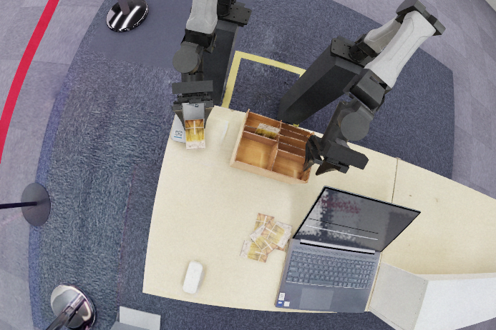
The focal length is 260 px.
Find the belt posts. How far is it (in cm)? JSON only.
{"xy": [131, 14], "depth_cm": 128.4}
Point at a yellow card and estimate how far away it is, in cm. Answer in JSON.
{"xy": [196, 141], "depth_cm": 68.9}
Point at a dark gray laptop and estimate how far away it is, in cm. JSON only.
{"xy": [345, 255], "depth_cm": 81.9}
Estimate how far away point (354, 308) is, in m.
0.828
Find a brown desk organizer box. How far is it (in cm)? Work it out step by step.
Position in the image: (259, 156)
Edges: (267, 177), (283, 123)
Span in the image = sqrt((283 - 267)**2 + (177 - 123)**2) = 56 px
True span ~ 16.1 cm
Distance from the camera = focal length * true span / span in the image = 260 * 16.1 / 56 = 74.8 cm
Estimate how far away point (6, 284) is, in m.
1.016
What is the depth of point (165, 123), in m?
1.390
